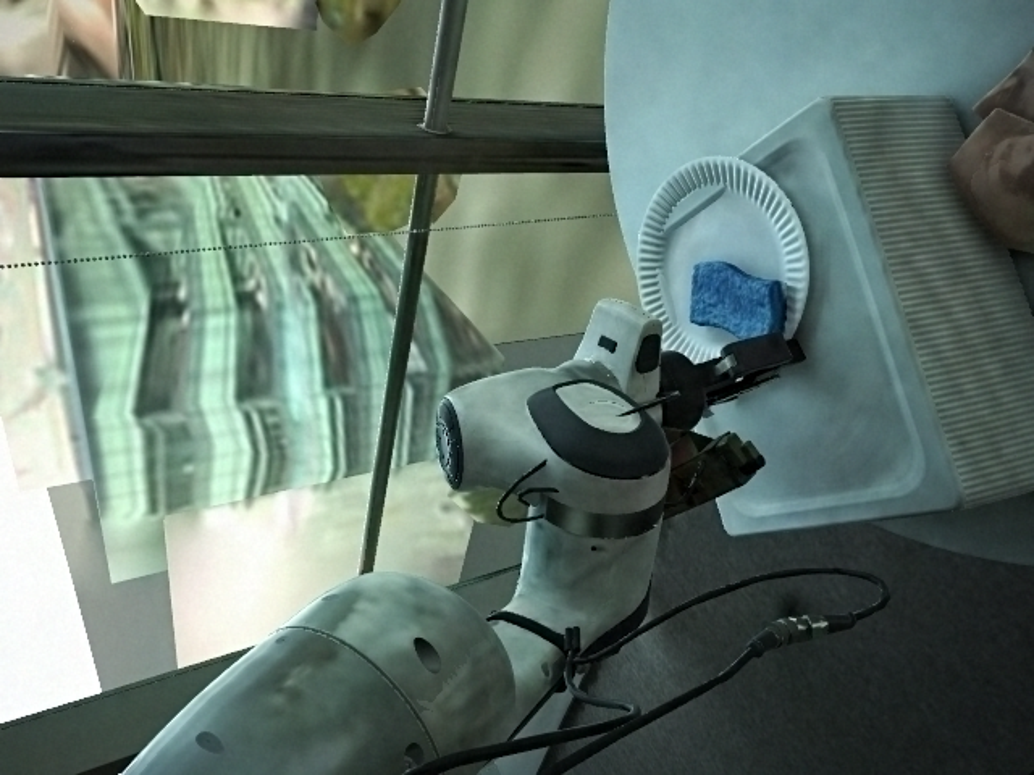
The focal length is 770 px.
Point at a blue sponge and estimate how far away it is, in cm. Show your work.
Pixel: (734, 310)
Edge pixels: (728, 331), (747, 274)
Size in the image = sqrt((747 - 728)**2 + (331 - 274)**2) = 60 px
True size ~ 5.8 cm
Distance from the camera = focal length * true size / size in the image = 770 * 5.8 / 60 = 74.4 cm
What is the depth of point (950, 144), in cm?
69.2
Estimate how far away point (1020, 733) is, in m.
1.494
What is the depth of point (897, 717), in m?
1.724
